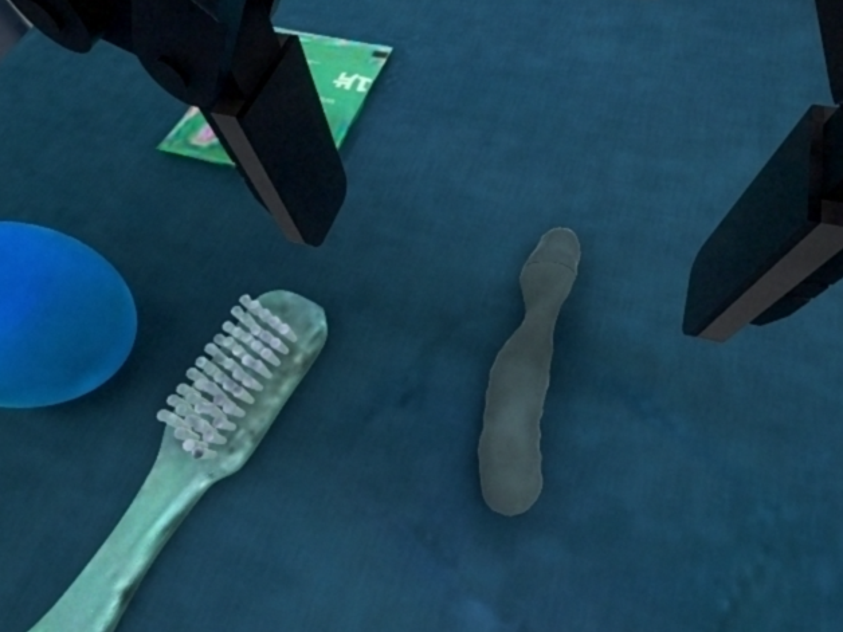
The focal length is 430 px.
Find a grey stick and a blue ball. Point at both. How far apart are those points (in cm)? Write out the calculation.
Grey stick: at (517, 405), depth ≈ 14.0 cm
Blue ball: at (43, 340), depth ≈ 13.4 cm
Gap across the image ≈ 14.9 cm
Depth gap = 14.0 - 13.4 = 0.6 cm
Straight-line distance = √(gap across the image² + depth gap²) = √(14.9² + 0.6²) = 14.9 cm
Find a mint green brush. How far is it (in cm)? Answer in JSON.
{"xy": [290, 337], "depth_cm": 16.3}
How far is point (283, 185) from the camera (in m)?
0.088
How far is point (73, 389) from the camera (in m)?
0.150
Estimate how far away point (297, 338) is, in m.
0.169
